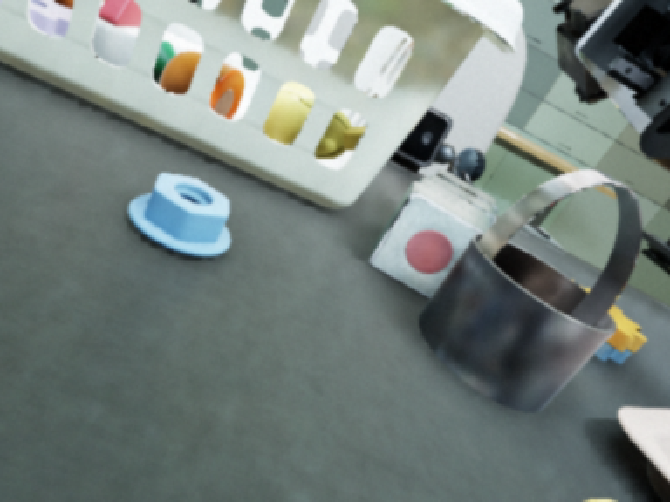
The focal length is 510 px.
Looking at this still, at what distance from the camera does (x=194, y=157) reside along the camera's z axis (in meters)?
0.228

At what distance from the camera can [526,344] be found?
0.537ft

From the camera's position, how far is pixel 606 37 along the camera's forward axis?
205 mm

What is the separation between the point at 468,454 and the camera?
142mm

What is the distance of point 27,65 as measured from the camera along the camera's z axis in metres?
0.206

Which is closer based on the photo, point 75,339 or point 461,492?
point 75,339

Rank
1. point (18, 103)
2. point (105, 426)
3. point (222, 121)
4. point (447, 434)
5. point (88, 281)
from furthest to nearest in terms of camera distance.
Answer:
point (222, 121), point (18, 103), point (447, 434), point (88, 281), point (105, 426)

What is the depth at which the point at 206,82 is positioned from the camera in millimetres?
211

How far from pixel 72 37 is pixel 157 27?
0.117 ft

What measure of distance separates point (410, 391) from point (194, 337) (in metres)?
0.067

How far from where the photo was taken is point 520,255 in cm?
20.9

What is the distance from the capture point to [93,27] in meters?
0.198

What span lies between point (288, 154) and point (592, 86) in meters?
0.175

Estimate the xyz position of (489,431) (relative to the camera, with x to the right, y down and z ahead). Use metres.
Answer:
(0.046, 0.054, 0.157)

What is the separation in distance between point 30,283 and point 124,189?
0.214ft

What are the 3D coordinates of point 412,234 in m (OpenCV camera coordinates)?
(0.031, -0.007, 0.209)

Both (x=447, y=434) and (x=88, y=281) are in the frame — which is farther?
(x=447, y=434)

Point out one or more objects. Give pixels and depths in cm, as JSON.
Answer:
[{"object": "white basket", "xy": [444, 54], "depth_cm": 21.0}]
